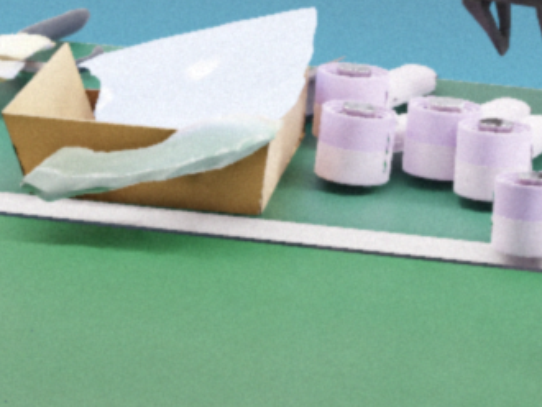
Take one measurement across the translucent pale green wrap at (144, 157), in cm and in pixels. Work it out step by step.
True span ≈ 21.5 cm
Opposite edges: (21, 182), (279, 130)
Span in pixels = √((279 - 21)² + (182 - 130)²) = 263 px
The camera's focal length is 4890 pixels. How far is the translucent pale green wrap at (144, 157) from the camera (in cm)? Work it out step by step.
Distance from the camera = focal length · true span / span in pixels = 4890 · 21.5 / 263 = 399.8 cm
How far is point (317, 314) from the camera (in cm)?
385.5
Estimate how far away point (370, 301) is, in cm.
388.3
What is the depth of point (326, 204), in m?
4.089
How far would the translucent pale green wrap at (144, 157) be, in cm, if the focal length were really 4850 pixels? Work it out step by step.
Distance from the camera = focal length · true span / span in pixels = 4850 · 21.5 / 263 = 396.5 cm
